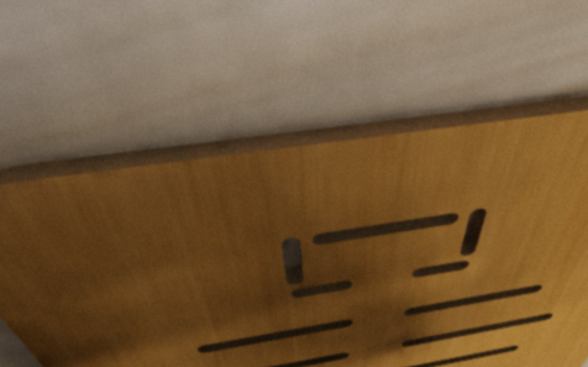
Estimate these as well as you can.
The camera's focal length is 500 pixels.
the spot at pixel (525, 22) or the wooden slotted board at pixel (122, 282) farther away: The wooden slotted board at pixel (122, 282).
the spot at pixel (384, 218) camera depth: 90 mm.
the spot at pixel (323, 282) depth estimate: 101 mm.
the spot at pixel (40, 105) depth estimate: 71 mm.
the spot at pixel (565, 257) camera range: 108 mm.
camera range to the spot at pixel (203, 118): 76 mm.
